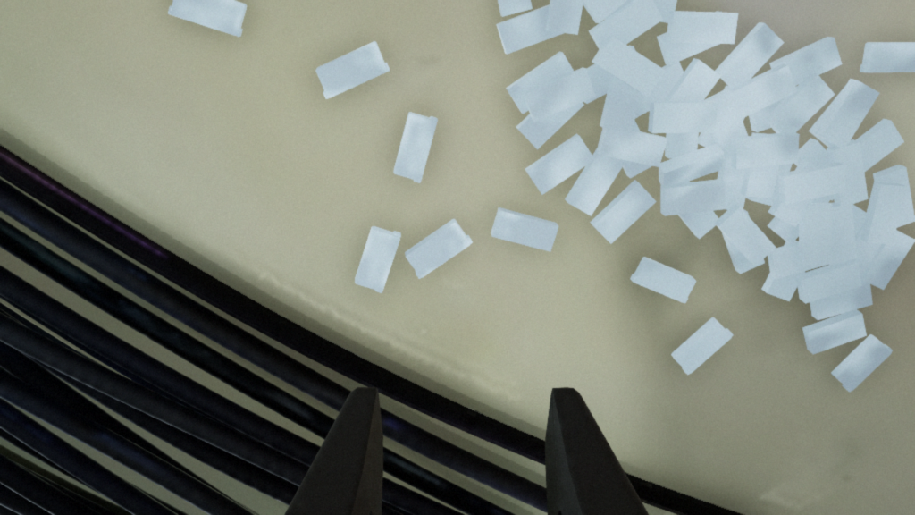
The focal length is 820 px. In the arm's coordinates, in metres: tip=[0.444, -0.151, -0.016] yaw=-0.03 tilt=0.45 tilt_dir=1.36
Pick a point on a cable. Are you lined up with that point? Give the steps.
Cable: pixel (79, 213)
Spot straight below the gripper: (433, 248)
Gap right in the image ≈ -0.073 m
Gap up in the image ≈ 0.011 m
Image right, in the arm's axes = (cos(yaw), sin(yaw)) = (cos(-0.03), sin(-0.03)) = (1.000, -0.030)
Image up, in the arm's axes = (-sin(yaw), cos(yaw)) = (0.030, 1.000)
Move = gap right * image right + gap up * image up = -0.073 * (1.000, -0.030) + 0.011 * (0.030, 1.000) = (-0.073, 0.013) m
Target = tip + move = (0.444, -0.151) + (-0.073, 0.013) = (0.371, -0.138) m
Length of the move = sqrt((-0.073)^2 + 0.013^2) = 0.074 m
Lined up (within 0.02 m)? 0.074 >= 0.02, so no
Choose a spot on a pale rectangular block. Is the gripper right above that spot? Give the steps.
Pale rectangular block: pixel (750, 47)
Spot straight below the gripper: (433, 248)
Gap right in the image ≈ 0.068 m
Gap up in the image ≈ 0.042 m
Image right, in the arm's axes = (cos(yaw), sin(yaw)) = (cos(-0.03), sin(-0.03)) = (1.000, -0.030)
Image up, in the arm's axes = (-sin(yaw), cos(yaw)) = (0.030, 1.000)
Move = gap right * image right + gap up * image up = 0.068 * (1.000, -0.030) + 0.042 * (0.030, 1.000) = (0.069, 0.040) m
Target = tip + move = (0.444, -0.151) + (0.069, 0.040) = (0.513, -0.111) m
Length of the move = sqrt(0.069^2 + 0.040^2) = 0.080 m
Lined up (within 0.02 m)? 0.080 >= 0.02, so no
